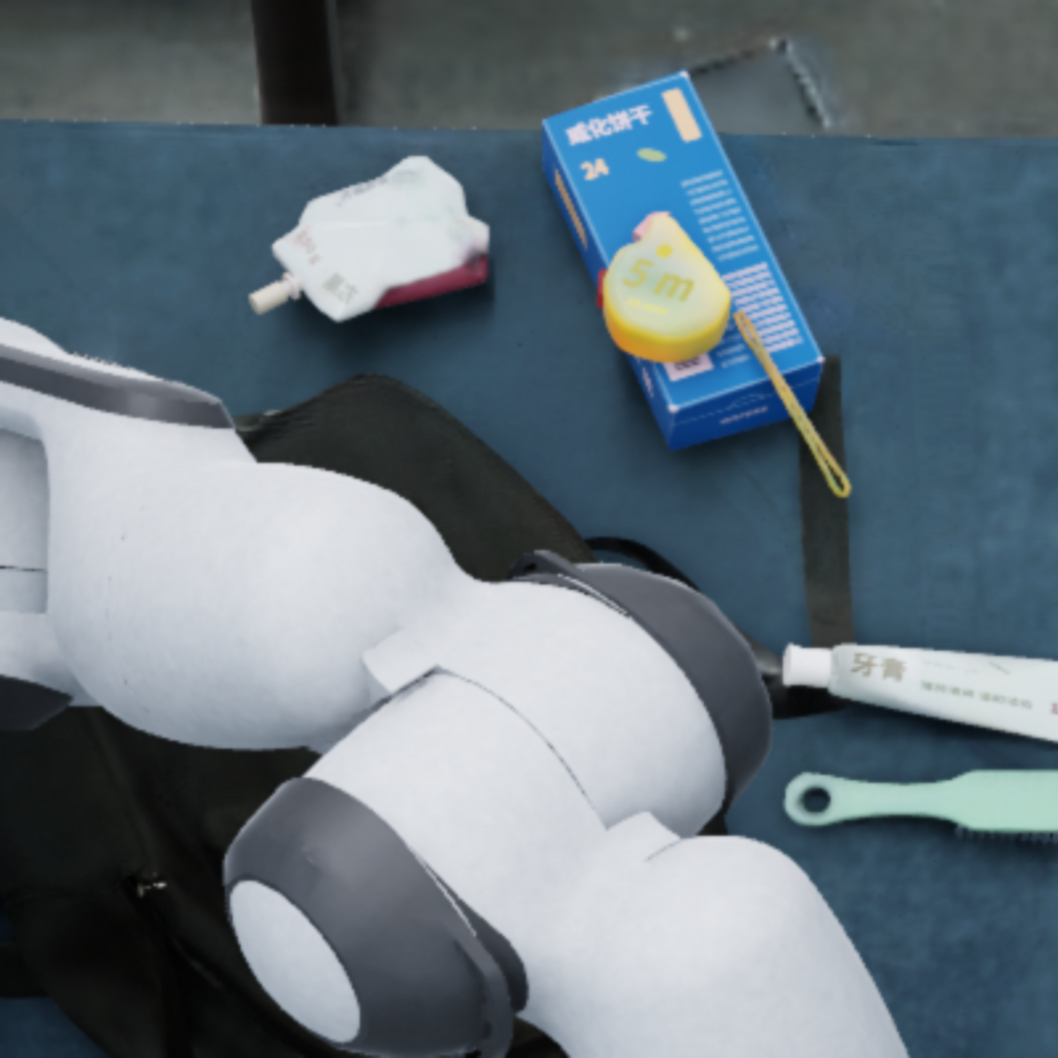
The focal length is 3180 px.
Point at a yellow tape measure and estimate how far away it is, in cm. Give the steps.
Pixel: (649, 284)
Endpoints: (619, 248), (705, 354)
Size in pixels = sqrt((705 - 619)^2 + (354 - 248)^2) = 136 px
Actual size ≈ 7.6 cm
Depth = focal length * actual size / size in pixels = 3180 * 7.6 / 136 = 177.7 cm
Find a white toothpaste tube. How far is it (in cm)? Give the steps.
Pixel: (916, 673)
Endpoints: (969, 724), (982, 653)
Size in pixels = sqrt((982 - 969)^2 + (724 - 653)^2) = 72 px
Actual size ≈ 4.2 cm
Depth = focal length * actual size / size in pixels = 3180 * 4.2 / 72 = 185.5 cm
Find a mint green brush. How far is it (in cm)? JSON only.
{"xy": [969, 805], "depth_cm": 170.6}
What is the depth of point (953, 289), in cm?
188.6
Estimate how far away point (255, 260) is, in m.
1.852
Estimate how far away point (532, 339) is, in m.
1.843
